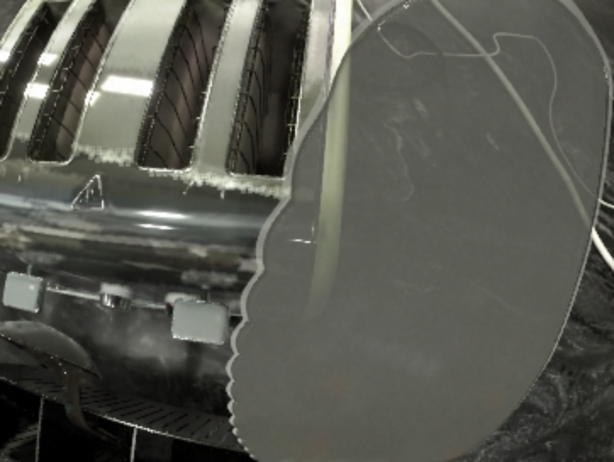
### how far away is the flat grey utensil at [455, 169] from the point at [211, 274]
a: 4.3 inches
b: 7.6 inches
b

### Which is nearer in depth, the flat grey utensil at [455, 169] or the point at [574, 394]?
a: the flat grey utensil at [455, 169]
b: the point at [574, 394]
a

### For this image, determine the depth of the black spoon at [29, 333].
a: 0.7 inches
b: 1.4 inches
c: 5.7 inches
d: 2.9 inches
c

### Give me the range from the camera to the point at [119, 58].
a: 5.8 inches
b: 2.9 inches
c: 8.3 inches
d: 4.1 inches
c

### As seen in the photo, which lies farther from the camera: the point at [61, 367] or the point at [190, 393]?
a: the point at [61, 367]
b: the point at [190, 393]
b

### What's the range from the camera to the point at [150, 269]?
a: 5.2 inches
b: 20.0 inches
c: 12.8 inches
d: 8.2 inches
d

